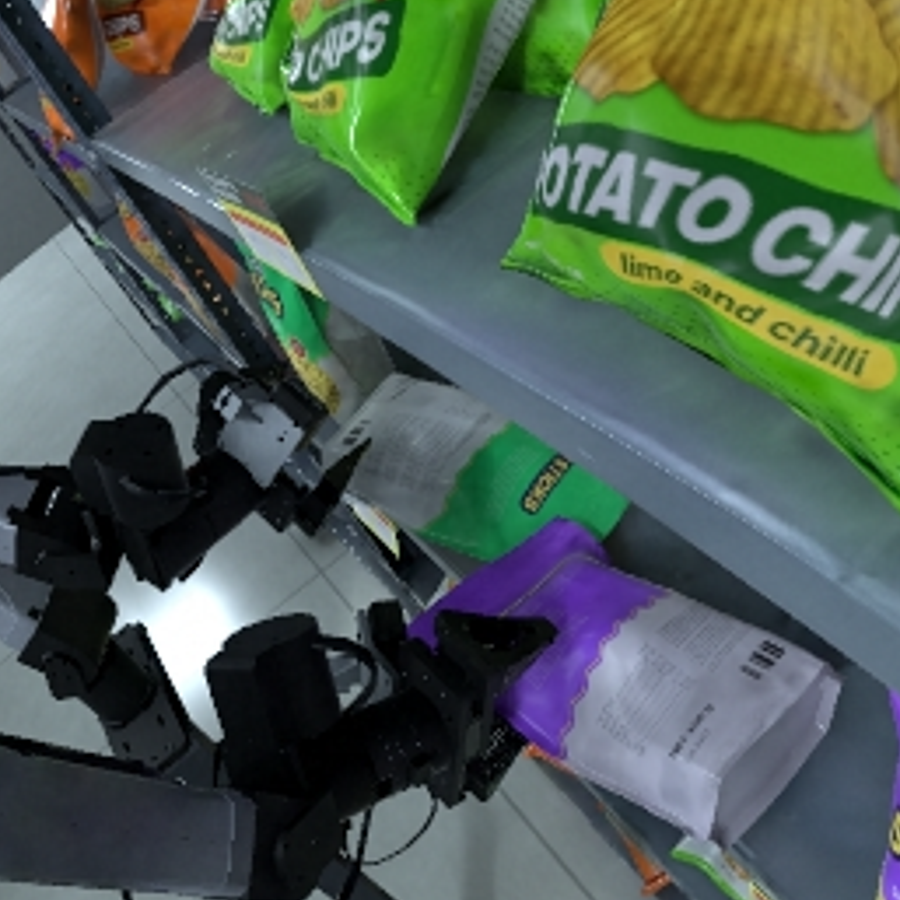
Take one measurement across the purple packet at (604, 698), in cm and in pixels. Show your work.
Physical span ~ 13.8 cm
Opposite edges: (565, 766), (669, 588)
Span in the image = sqrt((669 - 565)**2 + (766 - 588)**2) = 206 px
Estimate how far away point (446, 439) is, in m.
0.84
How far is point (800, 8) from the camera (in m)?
0.22
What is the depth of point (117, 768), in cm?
43.9
